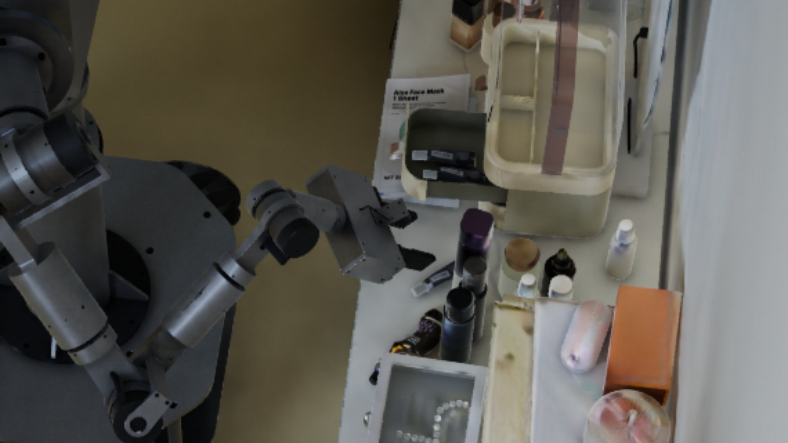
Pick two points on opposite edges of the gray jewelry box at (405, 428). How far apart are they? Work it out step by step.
Actual size ≈ 14.8 cm
Edges: (363, 422), (478, 439)
Size in pixels = √((478 − 363)² + (439 − 422)²) = 116 px
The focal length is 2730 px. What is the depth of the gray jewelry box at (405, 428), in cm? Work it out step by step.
Distance = focal length × actual size / size in pixels = 2730 × 14.8 / 116 = 348.3 cm
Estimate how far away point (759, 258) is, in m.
2.56
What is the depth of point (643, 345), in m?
3.37
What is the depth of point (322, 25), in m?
4.84
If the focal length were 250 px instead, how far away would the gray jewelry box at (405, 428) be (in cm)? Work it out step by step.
Distance = focal length × actual size / size in pixels = 250 × 14.8 / 116 = 31.9 cm
